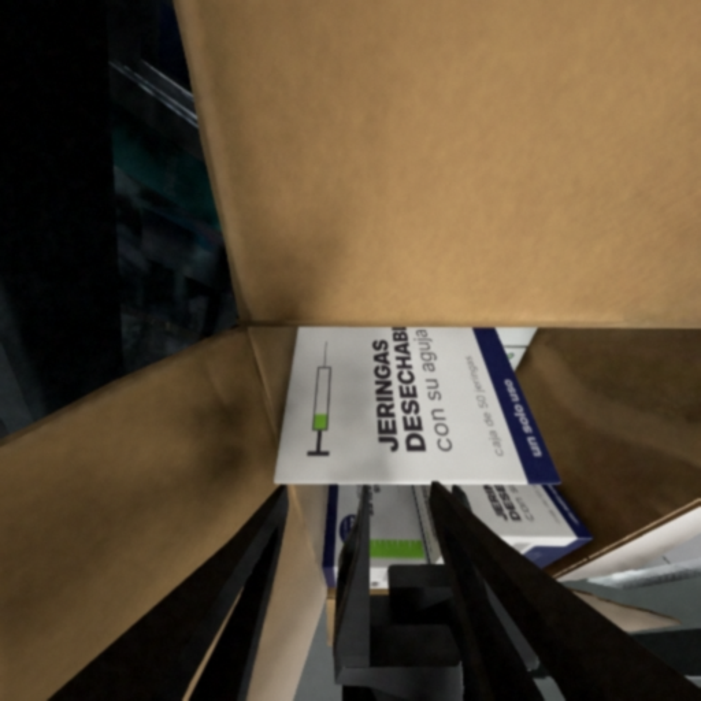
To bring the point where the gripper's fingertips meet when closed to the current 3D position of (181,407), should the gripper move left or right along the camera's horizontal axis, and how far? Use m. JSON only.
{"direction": "left", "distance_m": 0.070}

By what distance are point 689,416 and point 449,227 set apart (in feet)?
1.072

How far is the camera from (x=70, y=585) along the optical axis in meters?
0.063

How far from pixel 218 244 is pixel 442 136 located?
24.08 inches

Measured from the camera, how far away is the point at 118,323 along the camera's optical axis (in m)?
0.189

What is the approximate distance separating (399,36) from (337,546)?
55.1 cm

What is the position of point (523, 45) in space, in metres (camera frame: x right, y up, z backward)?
(0.051, 0.090, -0.062)

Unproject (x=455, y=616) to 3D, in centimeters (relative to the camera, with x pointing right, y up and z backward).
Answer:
(7.8, -19.9, -15.8)

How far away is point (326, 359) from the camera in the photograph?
0.175m

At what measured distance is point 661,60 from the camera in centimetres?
6.4

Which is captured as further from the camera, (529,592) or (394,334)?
(394,334)

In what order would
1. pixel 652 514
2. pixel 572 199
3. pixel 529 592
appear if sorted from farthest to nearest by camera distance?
pixel 652 514, pixel 572 199, pixel 529 592

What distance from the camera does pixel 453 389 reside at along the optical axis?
162 mm

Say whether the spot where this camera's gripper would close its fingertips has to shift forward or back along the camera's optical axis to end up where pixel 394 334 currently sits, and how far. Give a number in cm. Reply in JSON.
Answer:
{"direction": "forward", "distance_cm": 8.8}

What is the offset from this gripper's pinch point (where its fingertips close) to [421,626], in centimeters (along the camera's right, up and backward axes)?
(4.1, -10.6, -3.3)

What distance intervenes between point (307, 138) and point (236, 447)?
0.459 ft

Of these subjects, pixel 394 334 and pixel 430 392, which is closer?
pixel 430 392

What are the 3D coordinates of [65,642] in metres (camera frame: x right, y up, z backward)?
(-0.088, -0.090, -0.065)

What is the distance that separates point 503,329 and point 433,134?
0.372 metres

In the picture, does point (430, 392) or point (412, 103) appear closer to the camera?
point (412, 103)

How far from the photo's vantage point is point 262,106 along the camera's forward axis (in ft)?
0.223

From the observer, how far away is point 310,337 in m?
0.187

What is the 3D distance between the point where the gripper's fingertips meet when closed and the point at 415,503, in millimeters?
448

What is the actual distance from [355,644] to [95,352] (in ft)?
0.906

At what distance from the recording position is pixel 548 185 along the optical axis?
76mm

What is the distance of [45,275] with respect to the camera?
0.121 metres

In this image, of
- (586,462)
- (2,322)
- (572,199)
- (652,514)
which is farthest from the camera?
(586,462)
